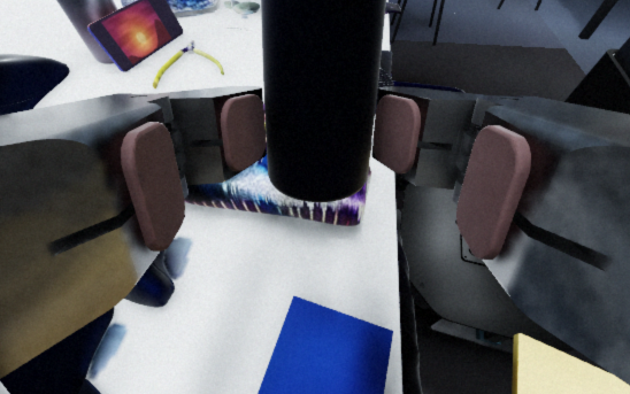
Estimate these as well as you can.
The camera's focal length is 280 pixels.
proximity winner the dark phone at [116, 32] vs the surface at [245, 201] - the surface at [245, 201]
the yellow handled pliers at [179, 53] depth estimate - 500 millimetres
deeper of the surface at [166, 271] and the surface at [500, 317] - the surface at [500, 317]
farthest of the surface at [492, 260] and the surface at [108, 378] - the surface at [108, 378]
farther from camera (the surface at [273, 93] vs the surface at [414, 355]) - the surface at [414, 355]
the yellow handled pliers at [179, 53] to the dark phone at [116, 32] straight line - 98 millimetres
